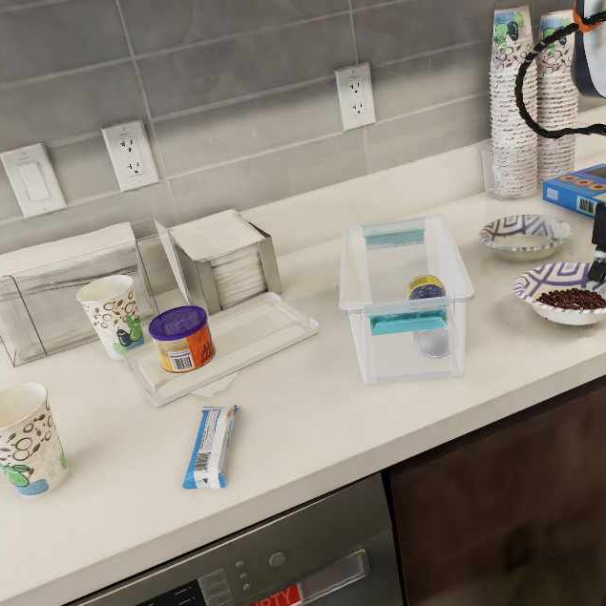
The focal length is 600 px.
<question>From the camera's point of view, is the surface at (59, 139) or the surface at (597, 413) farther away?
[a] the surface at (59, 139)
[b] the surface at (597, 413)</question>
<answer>[a] the surface at (59, 139)</answer>
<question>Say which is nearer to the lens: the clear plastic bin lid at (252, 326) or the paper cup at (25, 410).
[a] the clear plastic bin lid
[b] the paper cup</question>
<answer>[b] the paper cup</answer>
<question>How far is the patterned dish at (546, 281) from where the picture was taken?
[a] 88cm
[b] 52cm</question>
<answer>[a] 88cm</answer>
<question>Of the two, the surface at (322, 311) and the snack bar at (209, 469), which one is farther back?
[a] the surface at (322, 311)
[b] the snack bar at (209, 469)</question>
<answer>[a] the surface at (322, 311)</answer>
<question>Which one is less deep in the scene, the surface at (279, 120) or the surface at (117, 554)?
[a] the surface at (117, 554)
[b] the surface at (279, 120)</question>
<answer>[a] the surface at (117, 554)</answer>
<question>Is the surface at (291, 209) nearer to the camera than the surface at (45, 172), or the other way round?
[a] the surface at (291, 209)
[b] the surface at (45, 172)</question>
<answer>[b] the surface at (45, 172)</answer>
